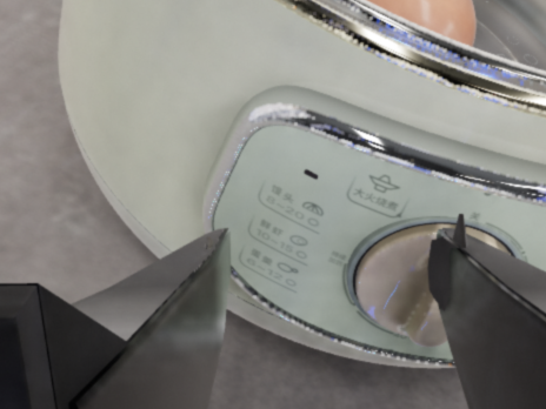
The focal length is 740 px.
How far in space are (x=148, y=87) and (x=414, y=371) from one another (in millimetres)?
140

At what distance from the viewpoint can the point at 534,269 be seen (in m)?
0.109

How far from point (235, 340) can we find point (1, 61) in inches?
6.09

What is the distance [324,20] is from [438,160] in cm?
3.8

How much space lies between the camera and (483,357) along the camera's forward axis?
0.360ft

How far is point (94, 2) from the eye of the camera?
20.8 centimetres

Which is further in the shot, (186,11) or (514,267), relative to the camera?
(186,11)

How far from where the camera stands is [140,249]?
0.269 metres

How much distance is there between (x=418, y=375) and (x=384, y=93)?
13.8 centimetres

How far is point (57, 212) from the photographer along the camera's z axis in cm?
27.0

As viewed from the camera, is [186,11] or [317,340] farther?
[317,340]

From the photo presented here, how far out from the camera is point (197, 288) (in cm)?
10.8

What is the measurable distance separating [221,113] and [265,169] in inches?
0.77

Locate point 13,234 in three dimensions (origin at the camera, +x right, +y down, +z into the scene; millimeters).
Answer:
(-90, 10, 260)

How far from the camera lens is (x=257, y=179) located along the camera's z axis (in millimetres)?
178

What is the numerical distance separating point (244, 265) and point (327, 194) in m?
0.036

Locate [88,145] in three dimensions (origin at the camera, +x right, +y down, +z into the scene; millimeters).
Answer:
(-58, -19, 238)

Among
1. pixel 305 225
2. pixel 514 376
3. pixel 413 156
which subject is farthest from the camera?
pixel 305 225

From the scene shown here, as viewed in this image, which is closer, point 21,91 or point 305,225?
point 305,225

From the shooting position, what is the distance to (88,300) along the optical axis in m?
0.097

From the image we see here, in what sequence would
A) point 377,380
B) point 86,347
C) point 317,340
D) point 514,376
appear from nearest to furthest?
point 86,347
point 514,376
point 317,340
point 377,380

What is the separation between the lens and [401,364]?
23.4 centimetres

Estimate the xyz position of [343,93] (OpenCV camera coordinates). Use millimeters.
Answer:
(15, -24, 163)
